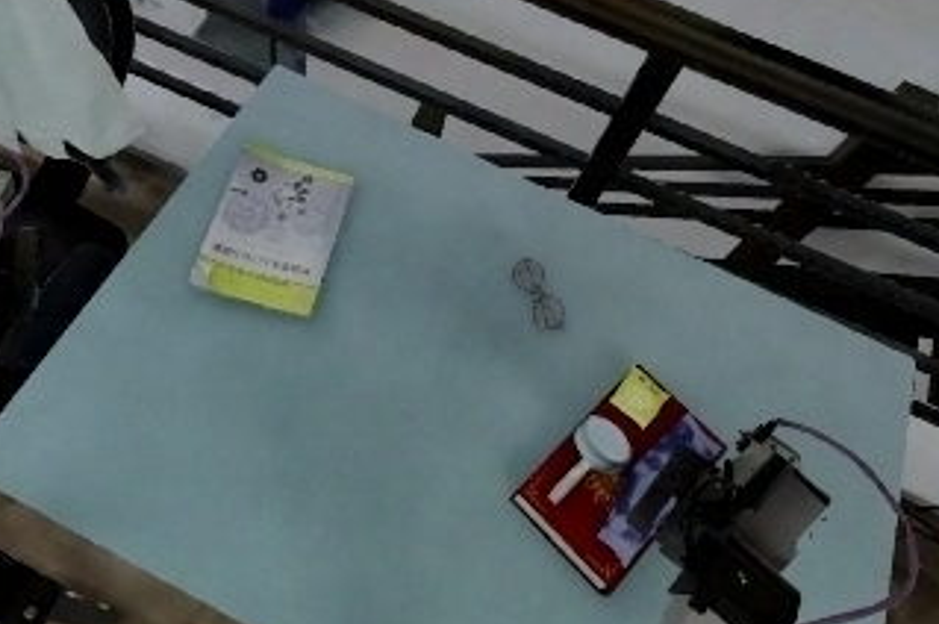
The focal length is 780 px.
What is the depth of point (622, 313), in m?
1.256
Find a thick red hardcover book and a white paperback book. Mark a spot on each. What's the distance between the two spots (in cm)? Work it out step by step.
Thick red hardcover book: at (578, 519), depth: about 103.5 cm
White paperback book: at (292, 231), depth: about 122.5 cm
Difference across the image: about 56.4 cm
Depth difference = 122.5 - 103.5 = 19.0 cm
Total distance = sqrt(difference across the image^2 + depth difference^2) = sqrt(56.4^2 + 19.0^2) = 59.5 cm
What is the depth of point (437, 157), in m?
1.356
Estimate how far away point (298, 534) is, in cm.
102.5
